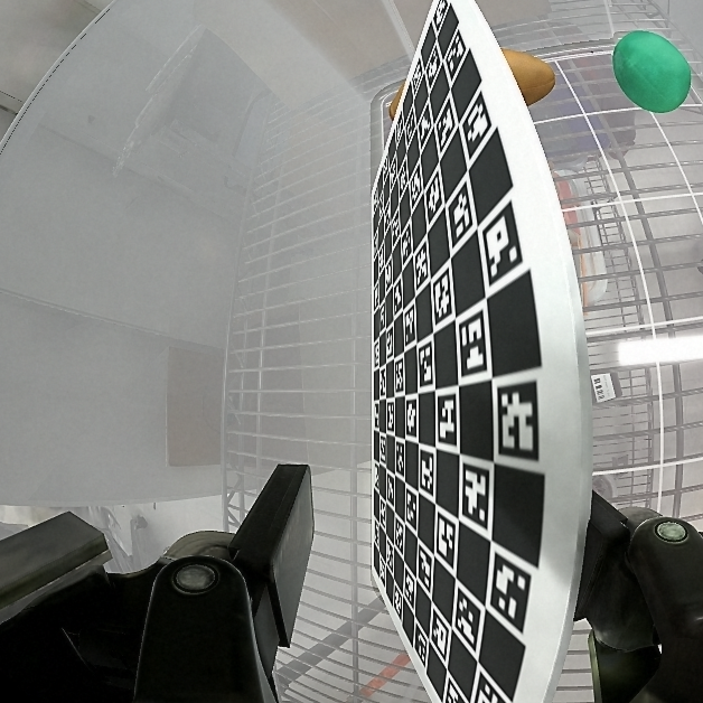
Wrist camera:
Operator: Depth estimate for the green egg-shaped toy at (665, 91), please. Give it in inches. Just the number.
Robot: 4.5
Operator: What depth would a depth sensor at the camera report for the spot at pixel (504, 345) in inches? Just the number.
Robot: 2.8
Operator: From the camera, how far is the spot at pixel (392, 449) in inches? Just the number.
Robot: 7.0
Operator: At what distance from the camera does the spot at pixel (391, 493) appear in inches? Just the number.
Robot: 6.9
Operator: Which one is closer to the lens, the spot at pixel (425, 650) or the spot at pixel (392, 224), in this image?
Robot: spot at pixel (425, 650)
